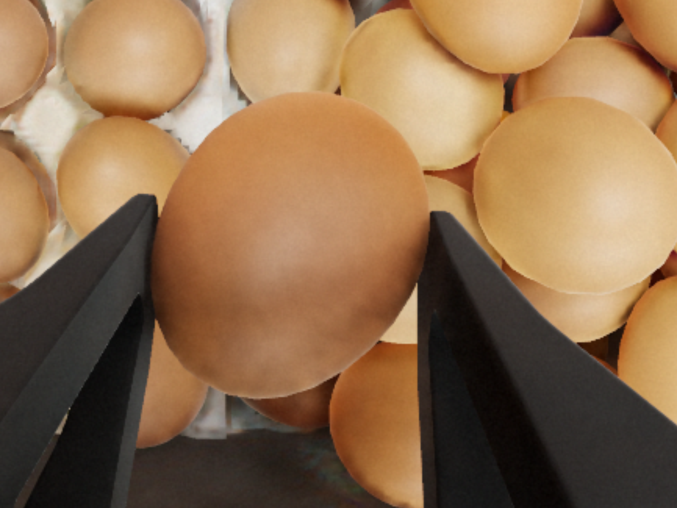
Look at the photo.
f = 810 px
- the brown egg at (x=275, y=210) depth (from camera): 0.098 metres.
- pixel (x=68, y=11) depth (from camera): 0.230 metres.
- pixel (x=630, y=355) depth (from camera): 0.190 metres.
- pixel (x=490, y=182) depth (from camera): 0.173 metres.
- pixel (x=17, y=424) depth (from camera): 0.063 metres.
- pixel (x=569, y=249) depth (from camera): 0.159 metres.
